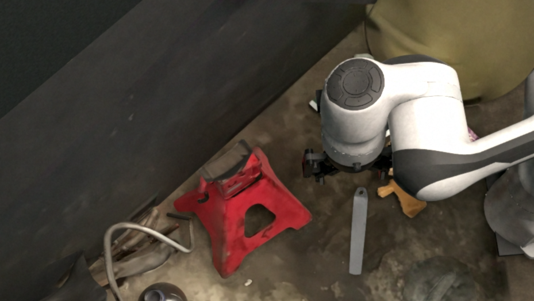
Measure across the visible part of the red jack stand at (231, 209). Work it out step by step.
True span ≈ 16.0 cm
Opposite edges: (205, 228), (278, 178)
Apparent span = √((278 - 205)² + (228 - 178)²) = 88 px
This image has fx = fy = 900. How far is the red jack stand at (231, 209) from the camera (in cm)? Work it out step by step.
Depth = focal length · true span / apparent span = 900 · 16.0 / 88 = 163.6 cm
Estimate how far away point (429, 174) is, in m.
1.077
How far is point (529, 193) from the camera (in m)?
1.448
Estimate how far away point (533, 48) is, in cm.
172.7
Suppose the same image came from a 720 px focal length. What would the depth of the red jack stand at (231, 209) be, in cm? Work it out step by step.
Depth = focal length · true span / apparent span = 720 · 16.0 / 88 = 130.9 cm
